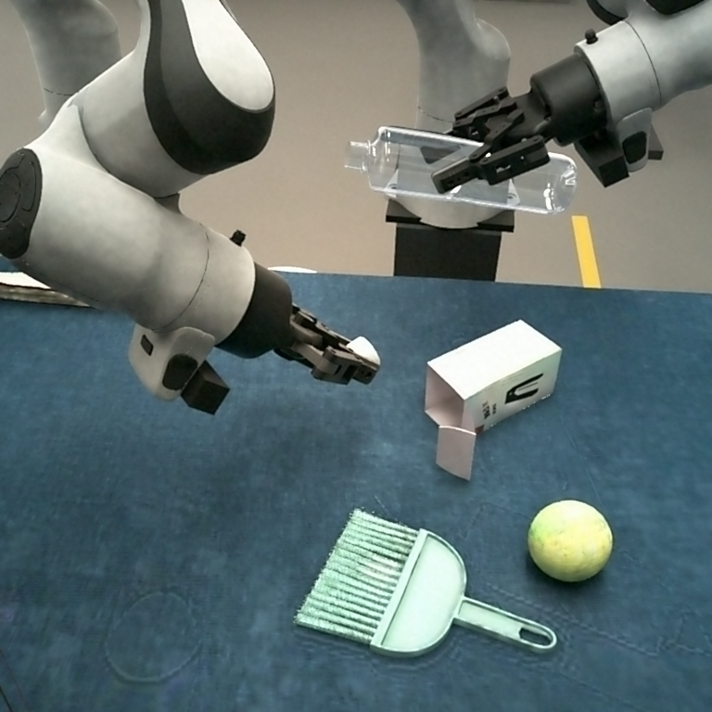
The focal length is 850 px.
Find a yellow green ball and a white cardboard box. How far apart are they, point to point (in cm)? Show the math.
Yellow green ball: at (576, 532), depth ≈ 66.9 cm
White cardboard box: at (472, 384), depth ≈ 80.1 cm
Offset in the image plane ≈ 12.9 cm
Depth offset = 80.1 - 66.9 = 13.2 cm
Total distance = √(offset in the image plane² + depth offset²) = √(12.9² + 13.2²) = 18.5 cm
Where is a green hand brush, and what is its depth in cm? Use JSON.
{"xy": [412, 588], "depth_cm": 69.3}
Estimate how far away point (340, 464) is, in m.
0.803
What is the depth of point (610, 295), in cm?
101.8
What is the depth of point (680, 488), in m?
0.787
